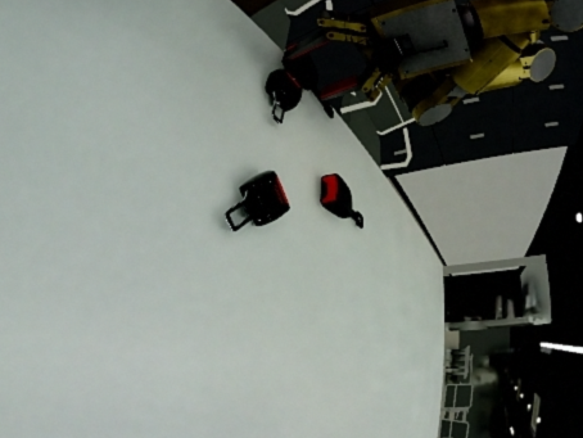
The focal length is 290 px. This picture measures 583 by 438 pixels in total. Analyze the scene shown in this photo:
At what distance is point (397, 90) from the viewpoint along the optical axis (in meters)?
0.464

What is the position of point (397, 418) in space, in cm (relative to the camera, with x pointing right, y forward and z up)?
(28.4, 60.9, -52.9)

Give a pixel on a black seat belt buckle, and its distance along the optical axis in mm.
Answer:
[342, 208], 436 mm

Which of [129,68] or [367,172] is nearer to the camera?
[129,68]

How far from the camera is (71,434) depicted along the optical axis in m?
0.115

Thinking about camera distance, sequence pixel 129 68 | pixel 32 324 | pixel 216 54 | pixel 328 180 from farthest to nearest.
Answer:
1. pixel 328 180
2. pixel 216 54
3. pixel 129 68
4. pixel 32 324

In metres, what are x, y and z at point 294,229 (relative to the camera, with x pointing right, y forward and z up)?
(0.004, 0.372, -0.013)

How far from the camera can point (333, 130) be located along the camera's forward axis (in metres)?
0.529

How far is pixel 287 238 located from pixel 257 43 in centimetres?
29.1

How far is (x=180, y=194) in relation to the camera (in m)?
0.241

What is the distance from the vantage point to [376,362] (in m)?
0.529

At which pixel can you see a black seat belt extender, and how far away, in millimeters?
[285,99], 374 millimeters

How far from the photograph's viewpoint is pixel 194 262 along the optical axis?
0.241 m

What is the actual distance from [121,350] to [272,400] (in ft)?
0.610

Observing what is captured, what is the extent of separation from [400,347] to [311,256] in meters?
0.472

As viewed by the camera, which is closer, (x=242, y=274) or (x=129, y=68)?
(x=129, y=68)

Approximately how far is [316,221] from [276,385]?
9.16 inches

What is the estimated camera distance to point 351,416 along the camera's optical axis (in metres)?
0.411

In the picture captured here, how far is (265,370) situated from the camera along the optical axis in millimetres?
280
